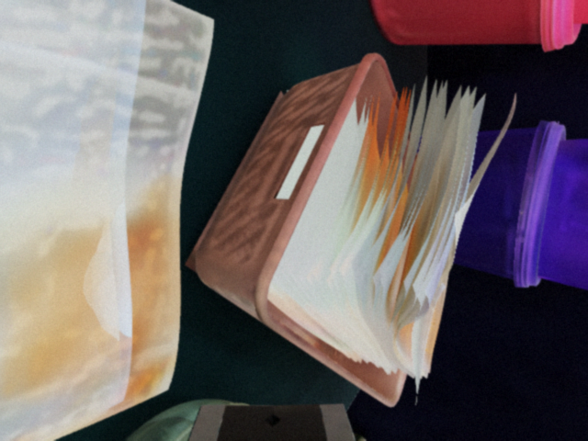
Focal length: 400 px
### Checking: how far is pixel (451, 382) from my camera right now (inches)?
33.3 inches.

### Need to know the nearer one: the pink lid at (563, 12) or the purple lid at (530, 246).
The pink lid.

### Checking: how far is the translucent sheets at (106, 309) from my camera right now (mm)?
186 millimeters.

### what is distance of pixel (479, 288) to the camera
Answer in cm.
72.8 centimeters.

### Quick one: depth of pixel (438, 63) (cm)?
62.5 centimeters.

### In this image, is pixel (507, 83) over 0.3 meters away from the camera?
Yes.

